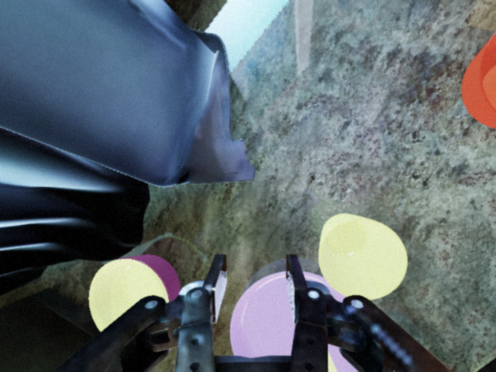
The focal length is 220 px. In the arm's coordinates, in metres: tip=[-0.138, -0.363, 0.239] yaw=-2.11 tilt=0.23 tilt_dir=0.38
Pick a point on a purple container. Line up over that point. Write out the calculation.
Purple container: pixel (157, 262)
Spot straight below the gripper: (279, 220)
Error right in the image ≈ -0.170 m
Error up in the image ≈ -0.061 m
Image right, in the arm's axes = (cos(yaw), sin(yaw)) = (cos(-2.11), sin(-2.11)) = (-0.513, -0.858)
Image up, in the arm's axes = (-sin(yaw), cos(yaw)) = (0.858, -0.513)
Move = error right · image right + error up · image up = -0.170 · (-0.513, -0.858) + (-0.061) · (0.858, -0.513) = (0.035, 0.177) m
Target = tip + move = (-0.138, -0.363) + (0.035, 0.177) = (-0.103, -0.186) m
Distance to move = √(0.035² + 0.177²) = 0.180 m
Lined up before moving (within 0.02 m)? 0.180 ≥ 0.02, so no
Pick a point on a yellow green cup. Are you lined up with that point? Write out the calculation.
Yellow green cup: pixel (359, 257)
Spot straight below the gripper: (279, 220)
Error right in the image ≈ 0.100 m
Error up in the image ≈ -0.039 m
Image right, in the arm's axes = (cos(yaw), sin(yaw)) = (cos(-2.11), sin(-2.11)) = (-0.513, -0.858)
Image up, in the arm's axes = (-sin(yaw), cos(yaw)) = (0.858, -0.513)
Move = error right · image right + error up · image up = 0.100 · (-0.513, -0.858) + (-0.039) · (0.858, -0.513) = (-0.085, -0.066) m
Target = tip + move = (-0.138, -0.363) + (-0.085, -0.066) = (-0.223, -0.429) m
Distance to move = √((-0.085)² + (-0.066)²) = 0.108 m
Lined up (within 0.02 m)? 0.108 ≥ 0.02, so no
